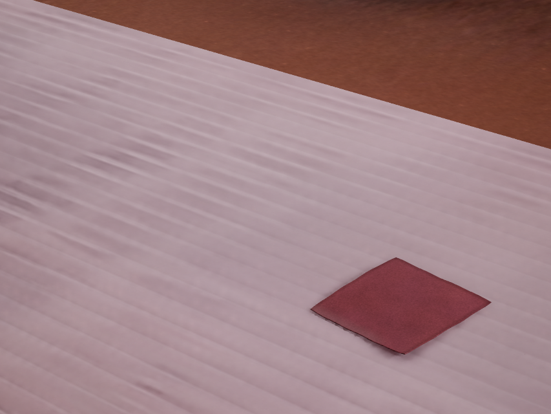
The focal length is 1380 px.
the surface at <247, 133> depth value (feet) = 4.0
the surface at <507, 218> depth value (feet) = 3.5
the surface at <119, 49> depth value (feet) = 4.6
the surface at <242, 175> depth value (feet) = 3.8
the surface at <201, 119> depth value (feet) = 4.1
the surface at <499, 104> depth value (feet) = 7.0
